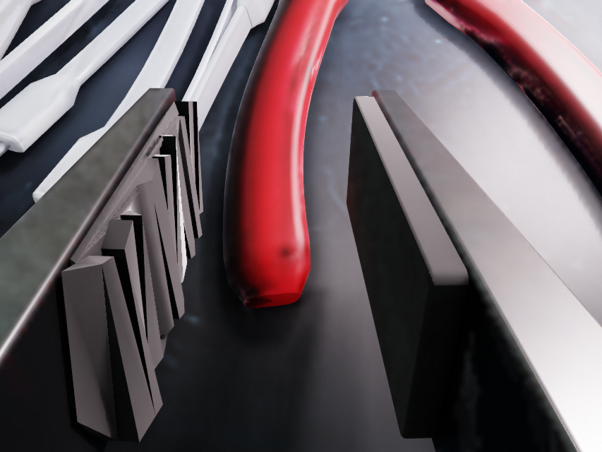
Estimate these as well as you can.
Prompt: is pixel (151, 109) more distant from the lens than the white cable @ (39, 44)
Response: Nope

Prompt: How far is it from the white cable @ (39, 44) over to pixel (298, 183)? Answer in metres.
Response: 0.07m

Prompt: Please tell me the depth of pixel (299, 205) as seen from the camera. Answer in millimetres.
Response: 94mm

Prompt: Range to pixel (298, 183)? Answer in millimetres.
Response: 97mm

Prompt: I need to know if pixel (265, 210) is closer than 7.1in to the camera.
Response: Yep

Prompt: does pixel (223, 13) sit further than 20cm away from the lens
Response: Nope

